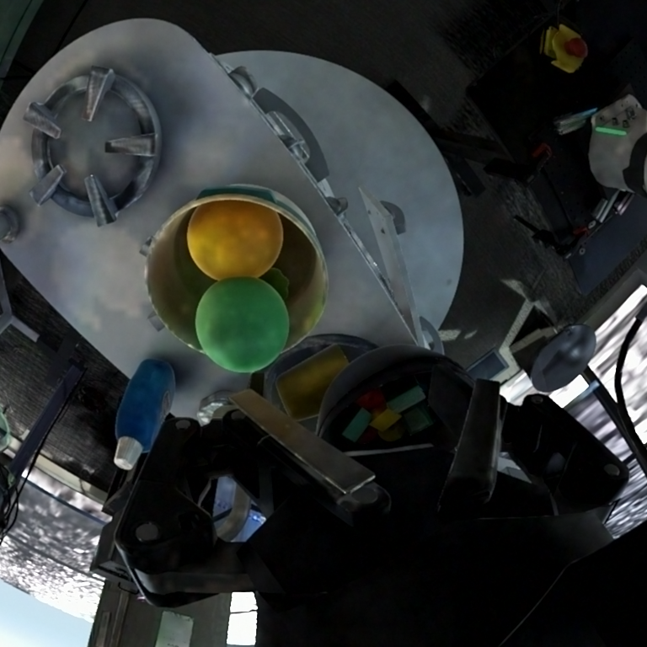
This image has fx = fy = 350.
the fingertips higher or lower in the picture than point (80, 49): lower
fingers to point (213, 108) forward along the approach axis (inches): 4
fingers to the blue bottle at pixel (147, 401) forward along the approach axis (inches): 5
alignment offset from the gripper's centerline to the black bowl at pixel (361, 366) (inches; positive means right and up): [1, -2]
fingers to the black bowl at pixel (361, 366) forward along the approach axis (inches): 5
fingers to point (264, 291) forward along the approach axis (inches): 2
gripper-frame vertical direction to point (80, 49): up
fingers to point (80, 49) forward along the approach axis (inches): 4
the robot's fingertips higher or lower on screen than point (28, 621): higher
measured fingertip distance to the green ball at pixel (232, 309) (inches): 3
